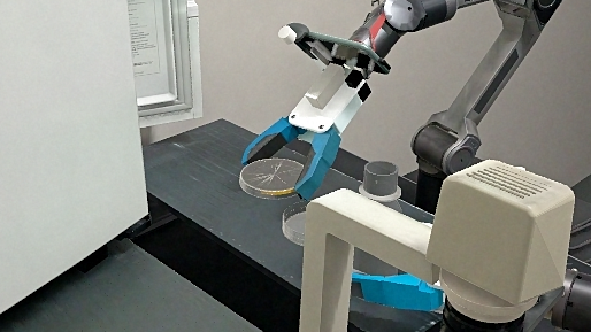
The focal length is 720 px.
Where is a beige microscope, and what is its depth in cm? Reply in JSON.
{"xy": [477, 224], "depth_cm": 43.4}
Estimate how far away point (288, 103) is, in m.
1.528
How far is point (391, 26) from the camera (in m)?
1.019
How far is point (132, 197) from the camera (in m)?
0.856
